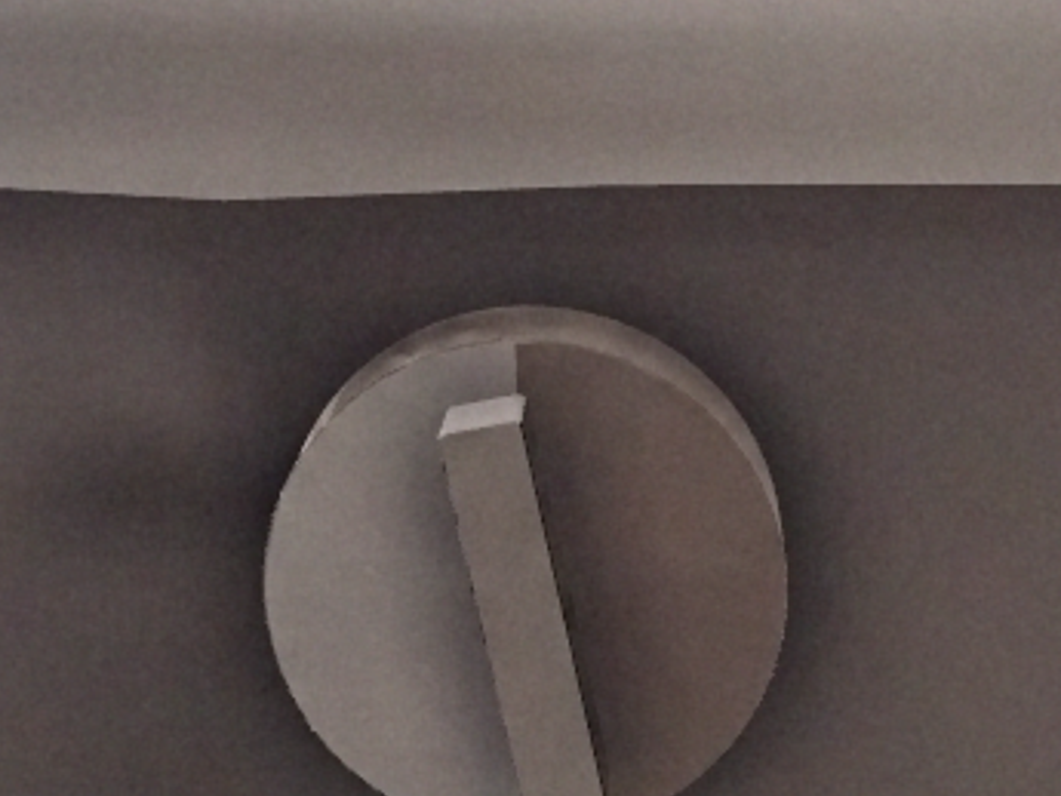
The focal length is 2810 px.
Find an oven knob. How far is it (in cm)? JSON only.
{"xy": [616, 542], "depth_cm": 21.9}
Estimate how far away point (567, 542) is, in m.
0.219
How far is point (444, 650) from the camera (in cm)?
22.1
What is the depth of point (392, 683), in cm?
22.2
